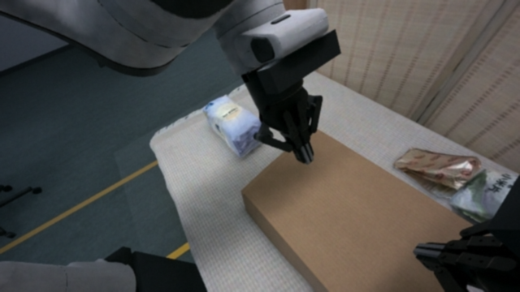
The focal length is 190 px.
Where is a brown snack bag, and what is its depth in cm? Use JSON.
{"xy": [435, 171], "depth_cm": 43.1}
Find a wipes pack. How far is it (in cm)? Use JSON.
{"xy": [229, 113], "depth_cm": 57.8}
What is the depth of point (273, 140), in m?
0.266
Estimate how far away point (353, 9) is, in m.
0.611
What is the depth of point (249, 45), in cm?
19.1
